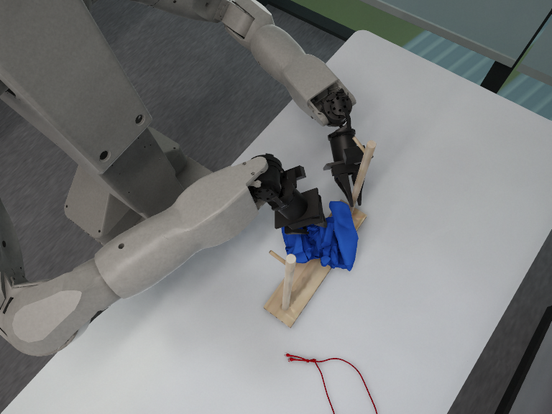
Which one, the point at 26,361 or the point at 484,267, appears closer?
the point at 484,267

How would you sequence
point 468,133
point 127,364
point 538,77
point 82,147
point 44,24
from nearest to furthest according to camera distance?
point 44,24 → point 82,147 → point 127,364 → point 468,133 → point 538,77

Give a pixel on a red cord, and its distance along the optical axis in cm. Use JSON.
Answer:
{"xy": [310, 360], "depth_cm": 85.4}

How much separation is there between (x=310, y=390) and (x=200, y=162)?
1.344 meters

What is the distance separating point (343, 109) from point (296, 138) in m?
0.285

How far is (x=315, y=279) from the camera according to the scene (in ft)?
3.000

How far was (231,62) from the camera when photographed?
85.96 inches

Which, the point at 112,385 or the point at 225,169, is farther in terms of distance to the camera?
the point at 112,385

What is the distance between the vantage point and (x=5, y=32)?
0.579 meters

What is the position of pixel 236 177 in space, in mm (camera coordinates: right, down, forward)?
(-68, -52, 663)

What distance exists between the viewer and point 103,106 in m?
0.807

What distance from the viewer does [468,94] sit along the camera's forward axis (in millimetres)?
1116

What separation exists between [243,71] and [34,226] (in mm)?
1338

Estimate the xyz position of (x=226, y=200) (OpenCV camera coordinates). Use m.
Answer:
(-0.083, -0.010, 0.640)

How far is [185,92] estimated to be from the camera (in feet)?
6.955

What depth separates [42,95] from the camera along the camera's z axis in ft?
2.233

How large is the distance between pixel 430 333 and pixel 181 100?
1.736 meters

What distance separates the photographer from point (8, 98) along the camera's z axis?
0.820 metres

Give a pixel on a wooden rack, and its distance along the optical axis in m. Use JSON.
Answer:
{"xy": [298, 282], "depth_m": 0.913}
